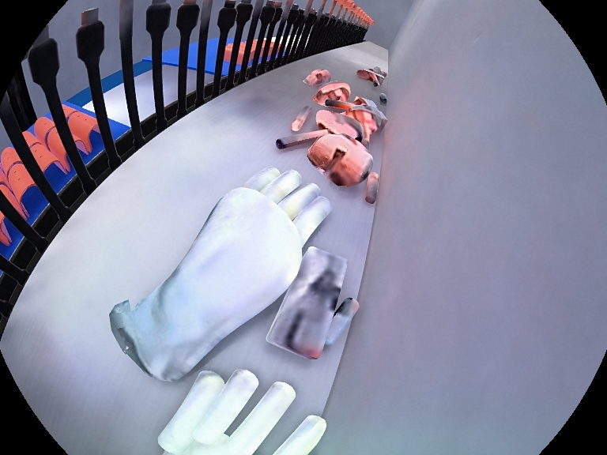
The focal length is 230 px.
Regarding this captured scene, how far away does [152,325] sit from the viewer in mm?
108

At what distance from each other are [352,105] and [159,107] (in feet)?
0.972

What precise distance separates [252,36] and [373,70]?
476 millimetres

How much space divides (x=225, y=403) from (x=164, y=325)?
58 mm

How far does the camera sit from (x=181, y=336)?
104mm

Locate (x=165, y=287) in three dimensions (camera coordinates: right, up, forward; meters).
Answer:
(-0.083, -0.036, 0.115)

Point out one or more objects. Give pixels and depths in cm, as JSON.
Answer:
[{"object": "white glove", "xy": [207, 434], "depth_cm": 8.0}, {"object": "grey rectangular block", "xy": [312, 294], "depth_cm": 14.5}, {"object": "black conveyor", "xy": [335, 36], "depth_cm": 71.7}]

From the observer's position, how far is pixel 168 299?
0.112 metres

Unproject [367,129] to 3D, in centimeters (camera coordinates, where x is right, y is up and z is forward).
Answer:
(9.3, 14.3, 29.8)

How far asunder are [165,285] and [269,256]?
0.223 feet

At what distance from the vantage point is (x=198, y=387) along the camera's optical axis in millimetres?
97

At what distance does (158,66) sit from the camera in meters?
0.157

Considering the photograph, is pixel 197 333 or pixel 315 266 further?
pixel 315 266

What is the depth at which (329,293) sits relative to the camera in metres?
0.148

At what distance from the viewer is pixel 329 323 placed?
0.136 m

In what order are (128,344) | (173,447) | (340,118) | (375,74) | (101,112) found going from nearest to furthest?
(173,447) < (128,344) < (101,112) < (340,118) < (375,74)

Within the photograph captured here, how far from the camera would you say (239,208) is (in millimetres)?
147

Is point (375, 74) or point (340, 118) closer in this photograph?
point (340, 118)
